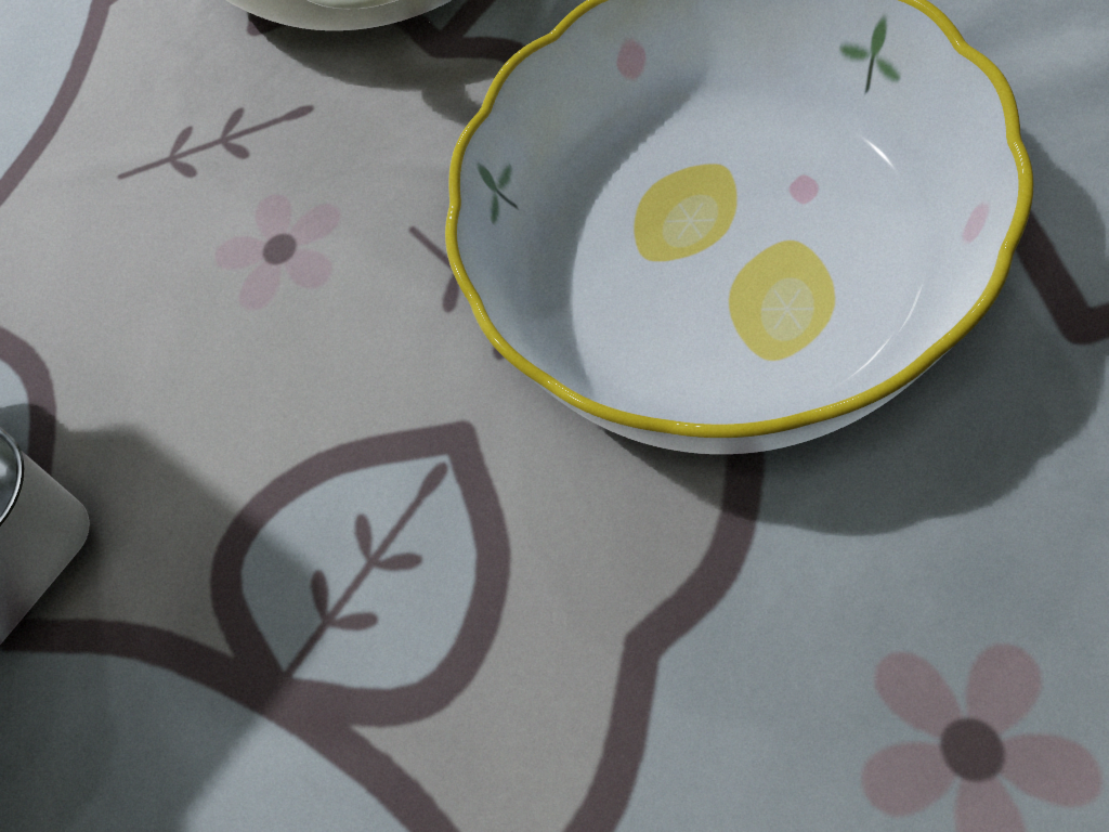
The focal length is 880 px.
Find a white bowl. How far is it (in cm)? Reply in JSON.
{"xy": [892, 181], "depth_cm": 25.2}
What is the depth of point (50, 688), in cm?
24.9
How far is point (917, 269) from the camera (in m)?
0.24
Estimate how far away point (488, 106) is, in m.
0.24
